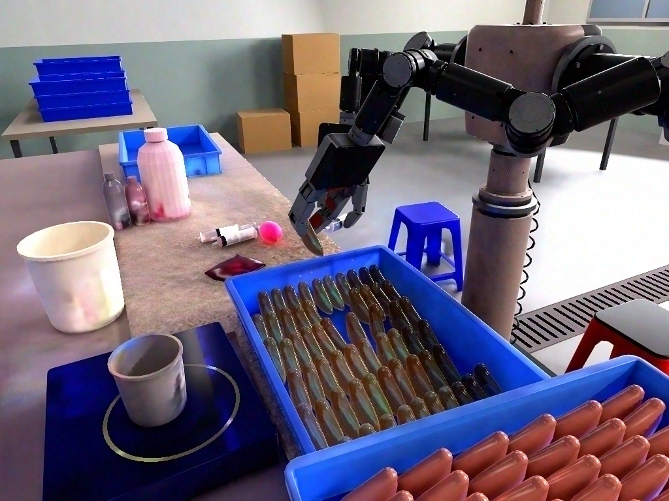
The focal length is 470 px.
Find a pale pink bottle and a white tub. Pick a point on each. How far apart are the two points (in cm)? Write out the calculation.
Pale pink bottle: at (162, 207), depth ≈ 157.9 cm
White tub: at (63, 255), depth ≈ 97.6 cm
Gap across the image ≈ 15.5 cm
Depth gap = 157.9 - 97.6 = 60.3 cm
Straight-line distance = √(gap across the image² + depth gap²) = √(15.5² + 60.3²) = 62.3 cm
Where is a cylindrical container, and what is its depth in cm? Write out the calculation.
Location: (163, 384)
Opposite edges: (136, 337), (172, 420)
Apparent span = √((172 - 136)² + (420 - 337)²) = 90 px
Physical span ≈ 14.6 cm
Depth = focal length × physical span / apparent span = 470 × 14.6 / 90 = 76.2 cm
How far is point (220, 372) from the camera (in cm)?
86.4
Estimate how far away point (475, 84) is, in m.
0.798
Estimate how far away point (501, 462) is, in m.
0.558
